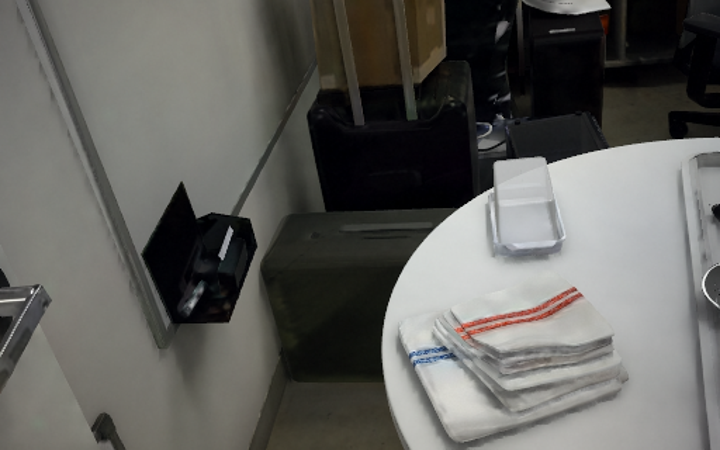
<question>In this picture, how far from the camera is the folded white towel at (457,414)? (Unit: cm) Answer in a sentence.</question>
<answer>The folded white towel at (457,414) lies at roughly 79.0 centimetres from the camera.</answer>
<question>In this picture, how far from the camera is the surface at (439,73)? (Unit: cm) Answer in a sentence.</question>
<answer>The surface at (439,73) lies at roughly 192.1 centimetres from the camera.</answer>
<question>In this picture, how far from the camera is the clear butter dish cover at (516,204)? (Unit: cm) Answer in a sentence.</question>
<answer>The clear butter dish cover at (516,204) lies at roughly 101.4 centimetres from the camera.</answer>
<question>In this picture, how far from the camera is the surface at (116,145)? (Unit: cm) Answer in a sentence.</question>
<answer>The surface at (116,145) lies at roughly 115.7 centimetres from the camera.</answer>
